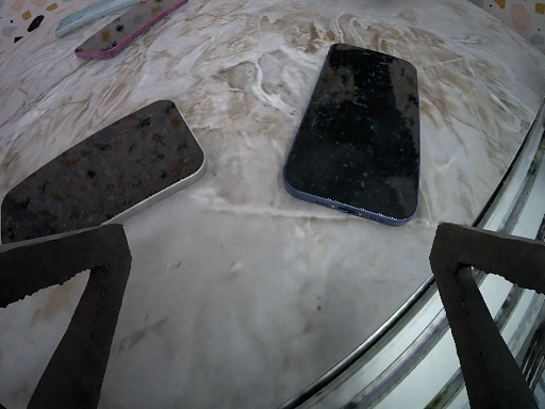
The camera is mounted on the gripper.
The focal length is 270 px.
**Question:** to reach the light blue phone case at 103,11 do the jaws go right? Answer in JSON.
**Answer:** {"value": false}

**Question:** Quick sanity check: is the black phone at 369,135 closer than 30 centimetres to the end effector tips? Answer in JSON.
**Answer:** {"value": true}

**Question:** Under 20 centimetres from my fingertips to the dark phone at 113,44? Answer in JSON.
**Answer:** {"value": false}

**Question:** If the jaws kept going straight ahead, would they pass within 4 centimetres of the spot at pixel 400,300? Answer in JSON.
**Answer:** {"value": false}

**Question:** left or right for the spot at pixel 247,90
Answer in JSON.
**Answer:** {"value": "left"}

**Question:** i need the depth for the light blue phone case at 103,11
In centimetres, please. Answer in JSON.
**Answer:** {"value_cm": 27.0}

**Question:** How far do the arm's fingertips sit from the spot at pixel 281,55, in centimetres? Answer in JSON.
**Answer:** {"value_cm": 17.9}

